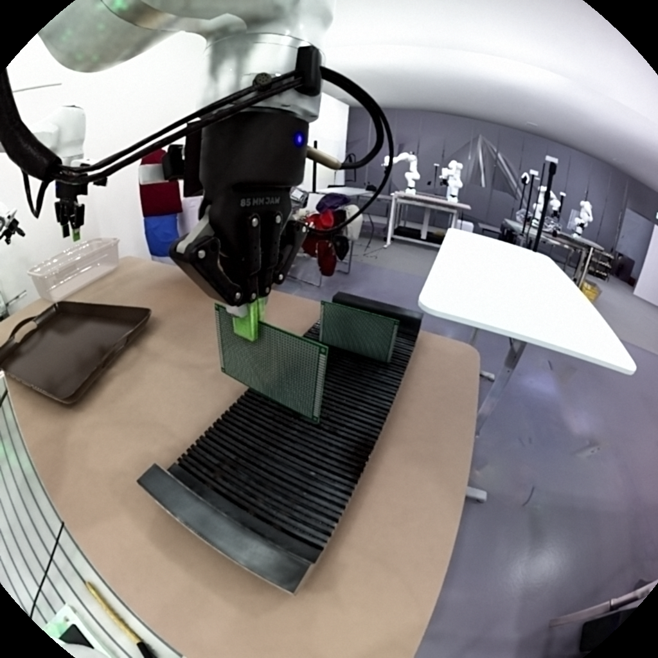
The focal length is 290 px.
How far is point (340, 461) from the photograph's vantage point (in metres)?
0.281

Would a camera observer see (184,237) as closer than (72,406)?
Yes

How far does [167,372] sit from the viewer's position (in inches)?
16.06

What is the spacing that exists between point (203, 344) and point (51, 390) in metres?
0.310

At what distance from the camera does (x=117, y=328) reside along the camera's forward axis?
49.4 centimetres

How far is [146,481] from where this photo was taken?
0.206 m

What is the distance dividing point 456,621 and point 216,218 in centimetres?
137.5

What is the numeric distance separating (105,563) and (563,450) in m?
2.081

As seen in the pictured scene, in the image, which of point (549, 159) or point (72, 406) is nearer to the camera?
point (72, 406)

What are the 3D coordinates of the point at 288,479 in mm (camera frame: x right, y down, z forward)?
(-41, 149, 256)

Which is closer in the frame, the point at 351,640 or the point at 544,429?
the point at 351,640

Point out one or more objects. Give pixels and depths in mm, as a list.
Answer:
- clear plastic box (71, 272): 598 mm
- dark brown tray (79, 358): 399 mm
- green pcb (277, 355): 235 mm

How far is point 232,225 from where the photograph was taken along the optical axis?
16.9 centimetres

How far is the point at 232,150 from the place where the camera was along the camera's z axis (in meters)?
0.138

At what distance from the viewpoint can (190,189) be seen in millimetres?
180

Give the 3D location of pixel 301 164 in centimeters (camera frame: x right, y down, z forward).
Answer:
(-1.8, -10.8, 16.7)

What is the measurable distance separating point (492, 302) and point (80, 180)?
0.813 metres

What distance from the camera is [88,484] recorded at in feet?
0.724
